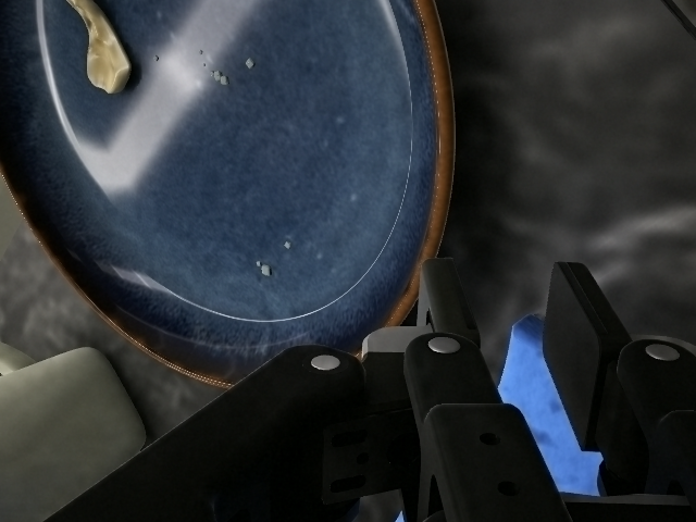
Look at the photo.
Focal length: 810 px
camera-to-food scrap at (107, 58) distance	30.3 cm
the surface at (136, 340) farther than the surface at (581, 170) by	10.7 cm
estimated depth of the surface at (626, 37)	20.6 cm
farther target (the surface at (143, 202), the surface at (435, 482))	the surface at (143, 202)
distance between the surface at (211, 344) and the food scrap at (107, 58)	11.6 cm
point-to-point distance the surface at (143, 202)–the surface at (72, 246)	4.3 cm
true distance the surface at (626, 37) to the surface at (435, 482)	14.7 cm
